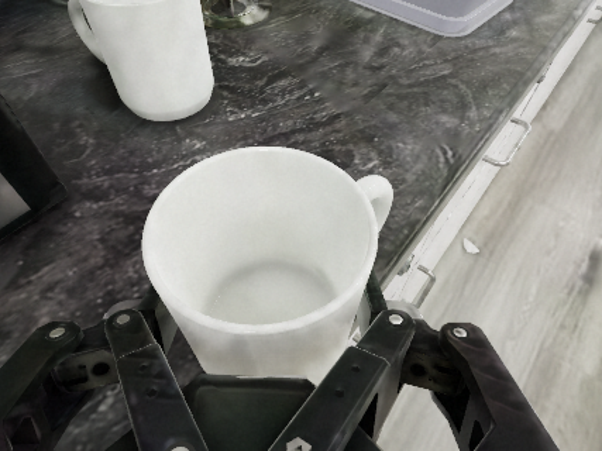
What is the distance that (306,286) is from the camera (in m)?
0.204

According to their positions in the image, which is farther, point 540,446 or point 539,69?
point 539,69

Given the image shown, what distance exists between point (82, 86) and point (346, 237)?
0.302 meters

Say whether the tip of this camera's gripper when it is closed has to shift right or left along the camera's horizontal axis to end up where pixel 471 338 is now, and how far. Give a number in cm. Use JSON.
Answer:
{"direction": "right", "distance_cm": 6.6}

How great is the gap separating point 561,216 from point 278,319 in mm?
1542

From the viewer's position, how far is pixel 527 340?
110.1 centimetres

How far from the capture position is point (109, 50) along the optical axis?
10.00 inches

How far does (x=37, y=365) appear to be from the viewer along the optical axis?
0.105m

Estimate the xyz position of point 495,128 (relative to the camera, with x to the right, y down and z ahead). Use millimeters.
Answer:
(160, -80, 311)

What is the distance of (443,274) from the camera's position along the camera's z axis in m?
1.231

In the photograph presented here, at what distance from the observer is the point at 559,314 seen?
115.1cm

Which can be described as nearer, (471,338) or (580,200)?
(471,338)

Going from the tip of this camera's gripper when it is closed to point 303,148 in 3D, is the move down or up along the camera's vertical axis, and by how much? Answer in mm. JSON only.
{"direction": "up", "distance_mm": 78}

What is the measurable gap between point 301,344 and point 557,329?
1.292m

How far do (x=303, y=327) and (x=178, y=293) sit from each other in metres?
0.066

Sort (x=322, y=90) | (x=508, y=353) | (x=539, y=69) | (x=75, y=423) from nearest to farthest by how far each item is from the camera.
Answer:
1. (x=75, y=423)
2. (x=322, y=90)
3. (x=539, y=69)
4. (x=508, y=353)

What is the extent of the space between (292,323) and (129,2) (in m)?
0.300

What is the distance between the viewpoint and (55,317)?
0.199 meters

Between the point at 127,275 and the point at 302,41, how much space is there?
0.293 m

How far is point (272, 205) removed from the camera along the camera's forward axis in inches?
6.84

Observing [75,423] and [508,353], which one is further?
[508,353]

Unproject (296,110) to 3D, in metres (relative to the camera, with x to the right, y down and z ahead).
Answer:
(-0.004, -0.096, 0.313)

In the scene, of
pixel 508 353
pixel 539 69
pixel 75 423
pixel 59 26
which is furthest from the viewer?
pixel 508 353

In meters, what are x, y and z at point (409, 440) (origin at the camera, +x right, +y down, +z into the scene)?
(0.269, 0.535, 0.937)

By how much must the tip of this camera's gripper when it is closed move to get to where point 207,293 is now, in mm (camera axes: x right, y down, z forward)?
(-34, 16, 16)

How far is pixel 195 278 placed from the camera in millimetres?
173

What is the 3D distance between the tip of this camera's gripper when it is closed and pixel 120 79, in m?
0.197
